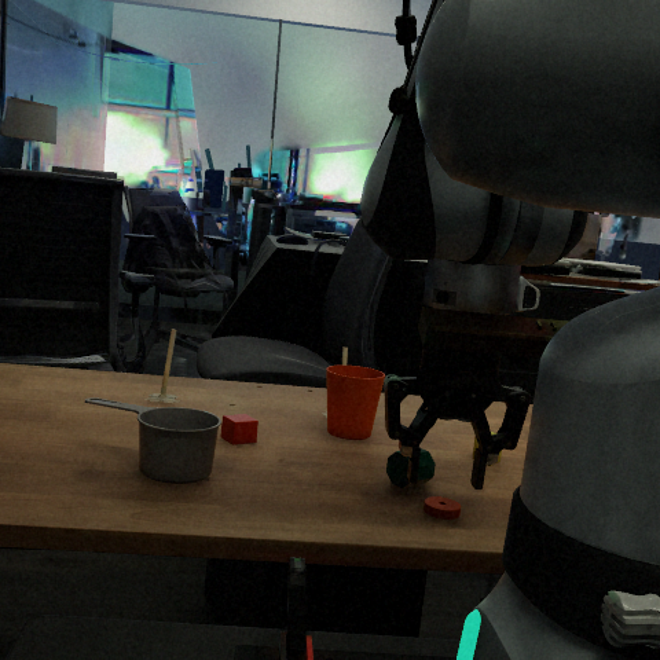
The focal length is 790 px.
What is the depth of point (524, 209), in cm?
61.3
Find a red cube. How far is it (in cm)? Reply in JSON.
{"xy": [237, 428], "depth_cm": 94.1}
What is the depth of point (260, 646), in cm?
54.2
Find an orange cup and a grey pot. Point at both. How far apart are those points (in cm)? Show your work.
Orange cup: pixel (347, 385), depth ≈ 99.3 cm
Grey pot: pixel (172, 447), depth ≈ 78.5 cm
Offset across the image ≈ 19.1 cm
Depth offset = 99.3 - 78.5 = 20.8 cm
Straight-line distance = √(offset across the image² + depth offset²) = √(19.1² + 20.8²) = 28.2 cm
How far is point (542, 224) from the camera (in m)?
0.618
